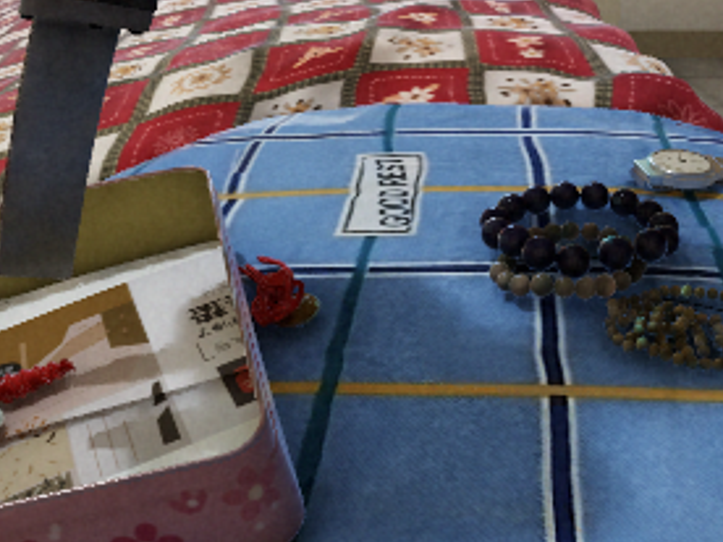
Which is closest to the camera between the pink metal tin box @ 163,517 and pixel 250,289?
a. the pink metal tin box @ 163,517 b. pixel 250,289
a. the pink metal tin box @ 163,517
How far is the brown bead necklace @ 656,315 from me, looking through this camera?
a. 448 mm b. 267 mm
b. 267 mm
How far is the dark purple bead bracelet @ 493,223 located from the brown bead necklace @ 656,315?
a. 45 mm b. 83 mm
b. 83 mm
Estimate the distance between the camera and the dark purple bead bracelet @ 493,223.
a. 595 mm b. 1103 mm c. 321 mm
c. 321 mm
